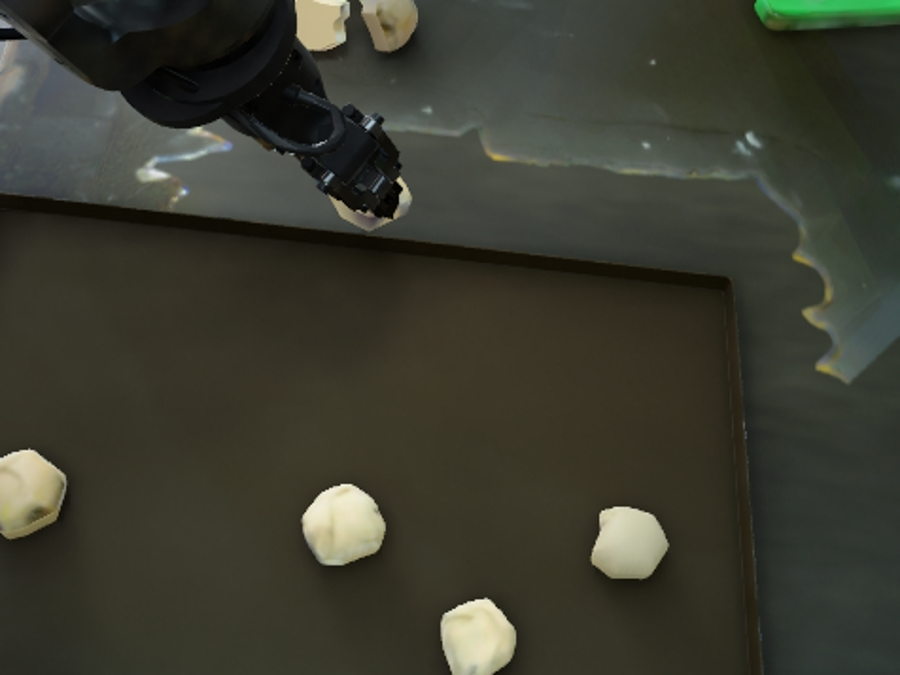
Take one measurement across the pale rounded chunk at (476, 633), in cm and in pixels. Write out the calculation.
Physical size ≈ 3.7 cm
Edges: (465, 603), (491, 673)
Apparent size = √((491 - 465)² + (673 - 603)²) = 75 px
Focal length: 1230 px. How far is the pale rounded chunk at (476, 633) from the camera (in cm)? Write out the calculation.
Distance = focal length · physical size / apparent size = 1230 · 3.7 / 75 = 60.7 cm
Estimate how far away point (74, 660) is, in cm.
59.6
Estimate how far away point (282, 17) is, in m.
0.489
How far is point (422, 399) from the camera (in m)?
0.708
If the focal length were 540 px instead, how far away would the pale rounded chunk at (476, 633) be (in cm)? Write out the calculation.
Distance = focal length · physical size / apparent size = 540 · 3.7 / 75 = 26.6 cm
